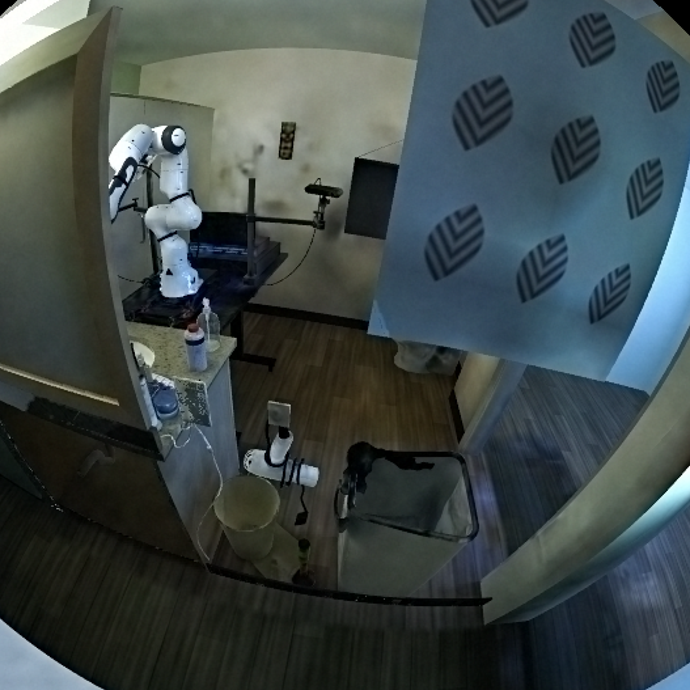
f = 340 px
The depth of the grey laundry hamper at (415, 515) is 123.8cm.
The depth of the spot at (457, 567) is 131.4cm.
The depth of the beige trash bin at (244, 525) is 131.8cm.
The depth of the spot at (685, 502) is 52.7cm.
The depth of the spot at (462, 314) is 46.5cm.
